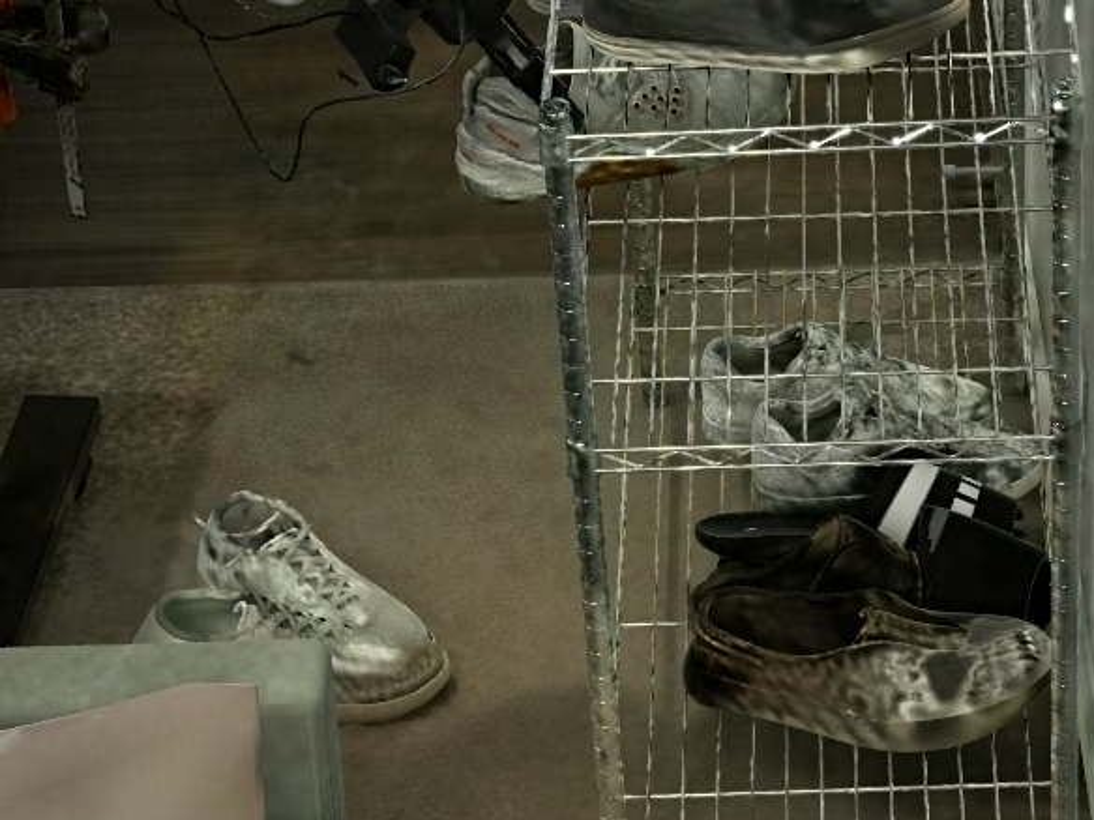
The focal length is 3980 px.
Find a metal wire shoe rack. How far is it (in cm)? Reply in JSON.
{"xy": [566, 251], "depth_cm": 297.9}
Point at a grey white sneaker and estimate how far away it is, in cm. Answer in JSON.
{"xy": [265, 547], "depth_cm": 380.4}
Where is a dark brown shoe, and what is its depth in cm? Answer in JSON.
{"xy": [924, 680], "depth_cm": 340.5}
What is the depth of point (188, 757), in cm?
242.3
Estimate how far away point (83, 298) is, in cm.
434.1
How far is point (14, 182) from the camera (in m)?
4.543
